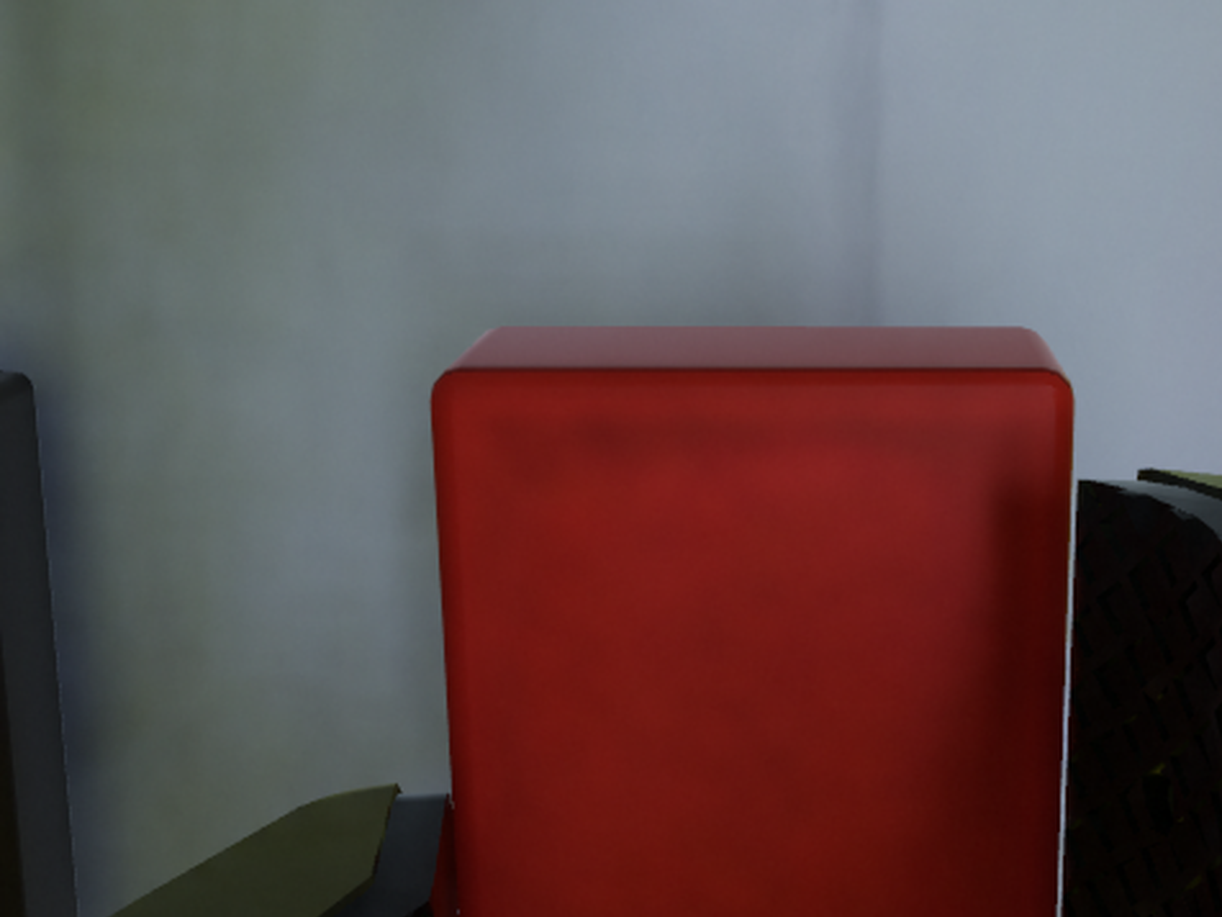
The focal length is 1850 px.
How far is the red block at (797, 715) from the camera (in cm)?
8.7
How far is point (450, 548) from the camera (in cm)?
8.5
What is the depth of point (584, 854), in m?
0.089
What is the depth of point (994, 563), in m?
0.085
